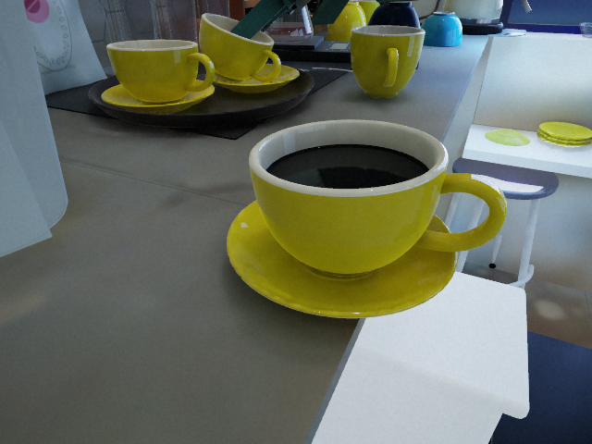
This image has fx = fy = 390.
Order the blue upturned cup at (x=450, y=31) and the yellow cup at (x=237, y=59) by distance to the camera: which is closest?
the yellow cup
Any idea how far the blue upturned cup at (x=450, y=31) is from point (x=553, y=127) in cm?
57.5 cm
Tell me how far into the scene point (x=237, y=107) sits, measured from the camera. [cm]
45.9 cm
What's the depth to point (x=370, y=58) in cm?
47.4 cm
